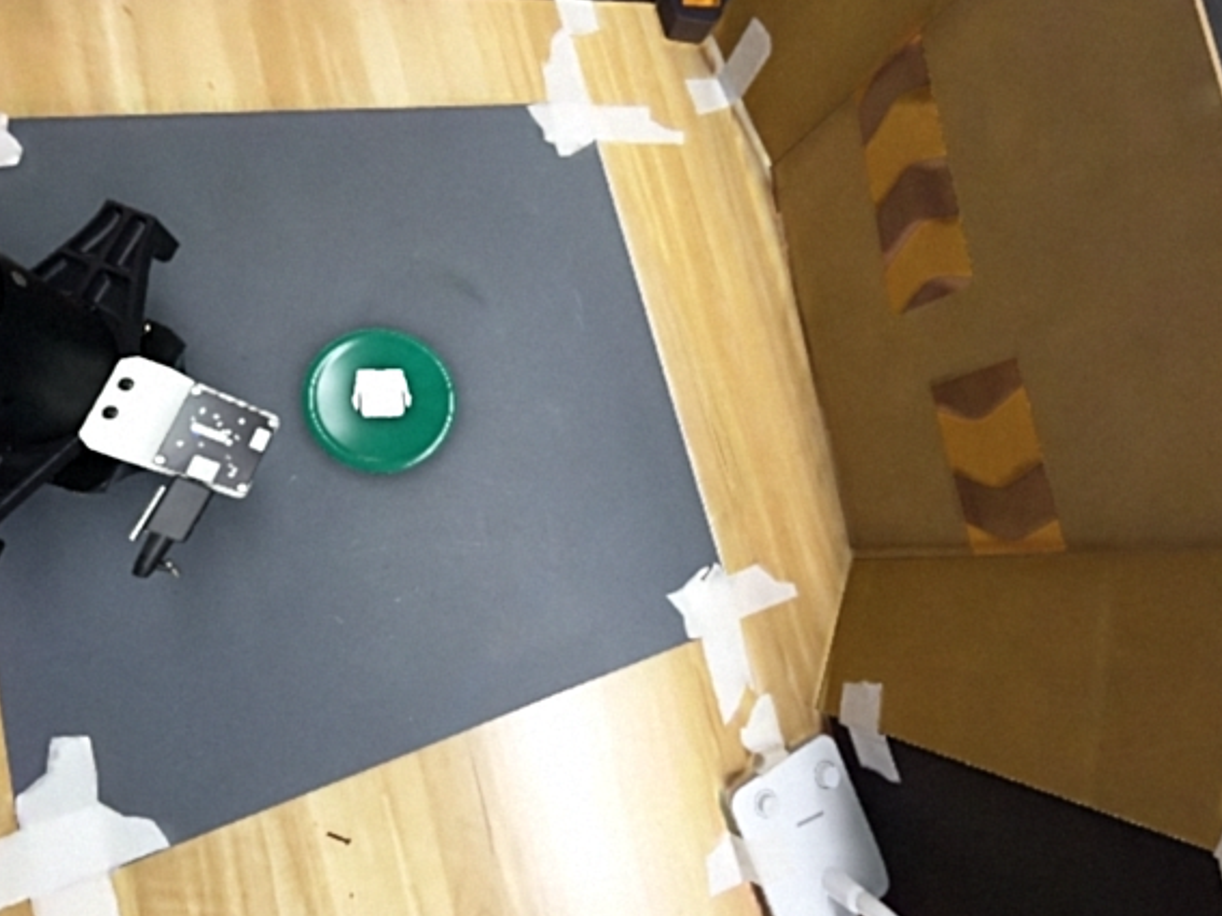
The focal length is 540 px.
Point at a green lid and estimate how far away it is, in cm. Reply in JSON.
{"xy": [332, 414], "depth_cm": 31.5}
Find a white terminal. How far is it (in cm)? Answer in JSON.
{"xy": [386, 401], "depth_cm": 31.3}
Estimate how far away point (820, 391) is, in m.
0.418
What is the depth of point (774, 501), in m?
0.396
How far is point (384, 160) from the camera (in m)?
0.357
